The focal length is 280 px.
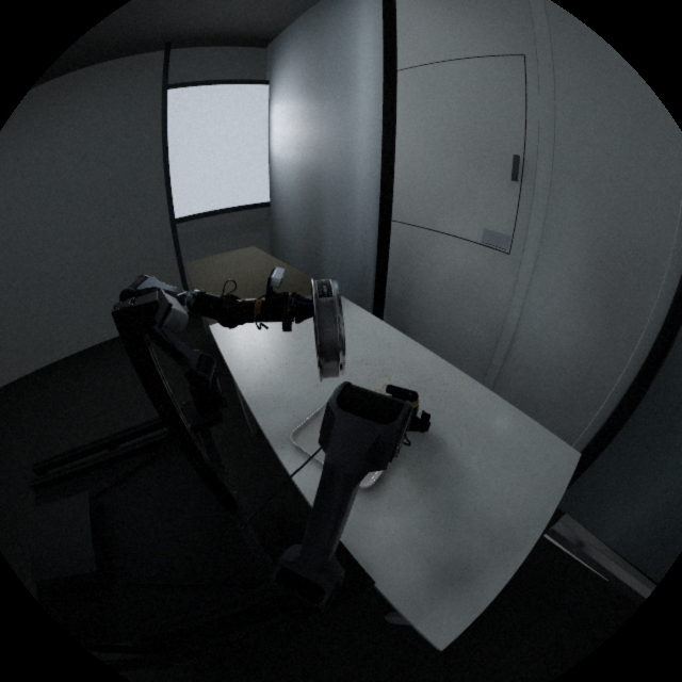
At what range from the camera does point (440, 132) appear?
1.019m

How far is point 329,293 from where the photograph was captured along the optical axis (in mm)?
477

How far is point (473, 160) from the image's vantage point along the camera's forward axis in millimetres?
962

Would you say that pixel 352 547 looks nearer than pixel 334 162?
Yes

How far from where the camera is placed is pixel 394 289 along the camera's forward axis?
5.539ft

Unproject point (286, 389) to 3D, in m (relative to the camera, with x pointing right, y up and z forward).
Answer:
(-0.176, -0.156, 0.866)

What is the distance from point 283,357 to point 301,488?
52.8 cm

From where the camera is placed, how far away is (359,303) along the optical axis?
2032mm

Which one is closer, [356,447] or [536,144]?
[356,447]

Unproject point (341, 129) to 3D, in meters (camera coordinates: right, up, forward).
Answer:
(0.004, 1.461, 1.516)

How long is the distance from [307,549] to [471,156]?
1446 millimetres

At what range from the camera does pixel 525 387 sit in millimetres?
1127

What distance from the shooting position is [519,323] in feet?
3.535

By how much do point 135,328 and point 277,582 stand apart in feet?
1.314

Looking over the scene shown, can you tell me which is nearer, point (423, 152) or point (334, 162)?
point (423, 152)

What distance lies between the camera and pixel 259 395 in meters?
0.837

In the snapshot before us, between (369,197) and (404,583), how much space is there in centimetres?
183.0
